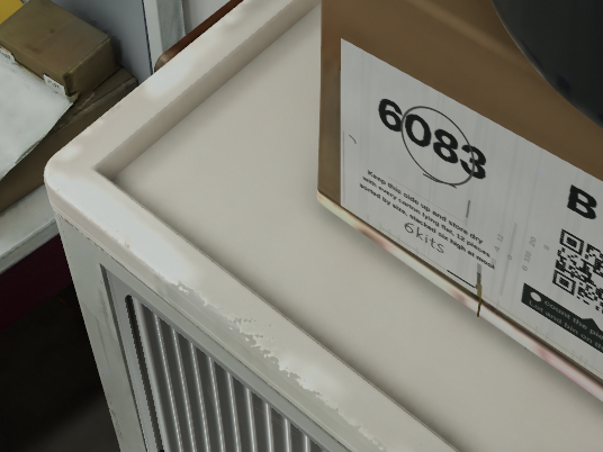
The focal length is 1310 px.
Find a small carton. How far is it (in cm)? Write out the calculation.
Position in the image: (81, 68)
Opposite edges: (13, 12), (102, 82)
Apparent size = √((102 - 13)² + (82 - 12)²) = 113 px
True size ≈ 13.9 cm
Distance = focal length × true size / apparent size = 1310 × 13.9 / 113 = 161.1 cm
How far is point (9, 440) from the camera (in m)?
2.21
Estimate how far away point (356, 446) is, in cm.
50.8
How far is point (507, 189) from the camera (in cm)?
46.0
